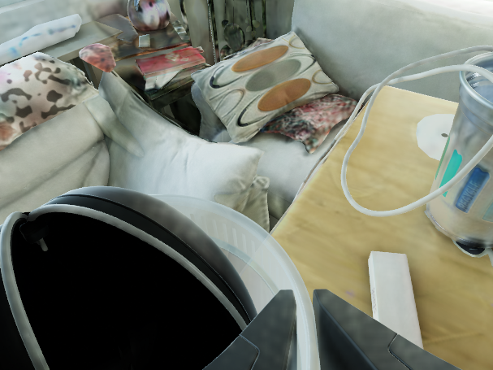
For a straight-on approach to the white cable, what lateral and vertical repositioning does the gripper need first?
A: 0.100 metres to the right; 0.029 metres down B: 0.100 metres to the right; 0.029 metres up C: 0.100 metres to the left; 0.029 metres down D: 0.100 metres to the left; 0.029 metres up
B
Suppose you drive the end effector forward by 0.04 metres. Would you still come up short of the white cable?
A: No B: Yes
B
